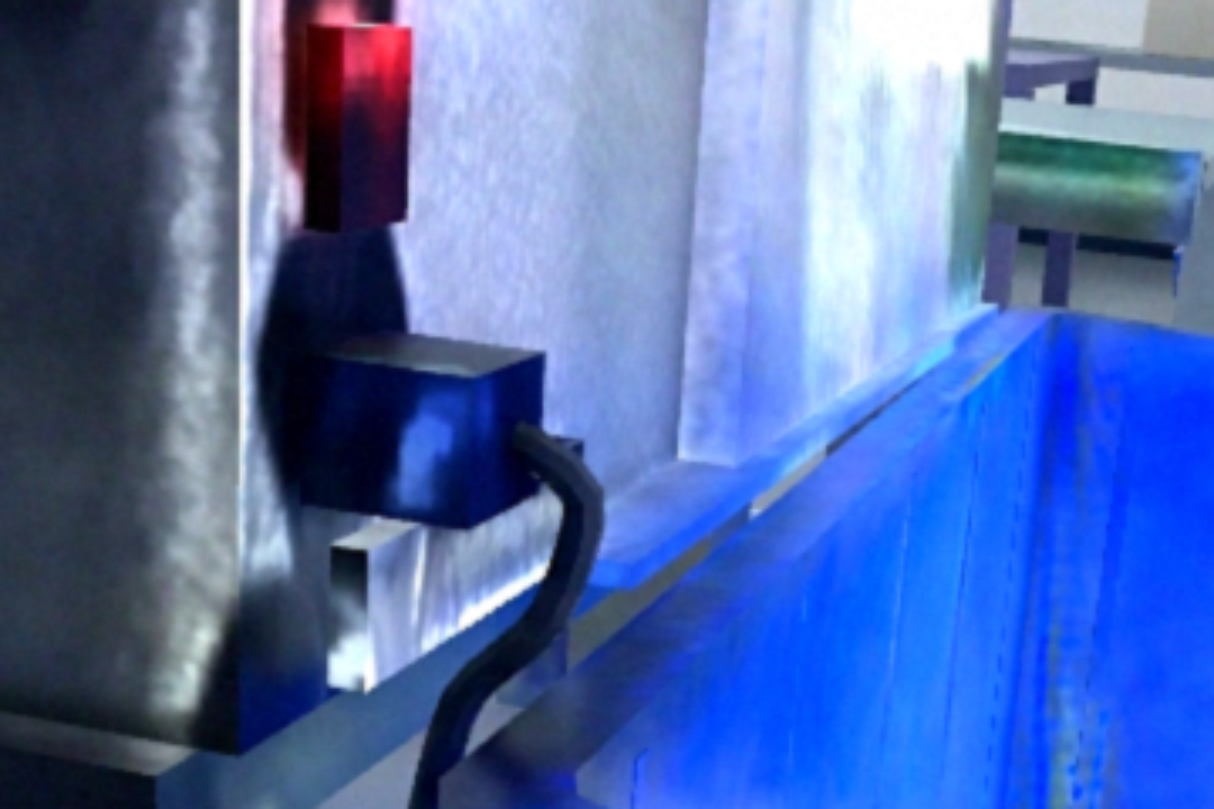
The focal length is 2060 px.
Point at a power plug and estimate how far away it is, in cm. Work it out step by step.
Pixel: (402, 426)
Edge pixels: (300, 420), (512, 438)
Size in the image = sqrt((512 - 300)^2 + (438 - 420)^2) = 213 px
True size ≈ 2.9 cm
Distance from the camera = focal length * true size / size in the image = 2060 * 2.9 / 213 = 28.0 cm
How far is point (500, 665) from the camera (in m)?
0.306
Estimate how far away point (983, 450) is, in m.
0.632
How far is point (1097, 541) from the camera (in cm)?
77.0
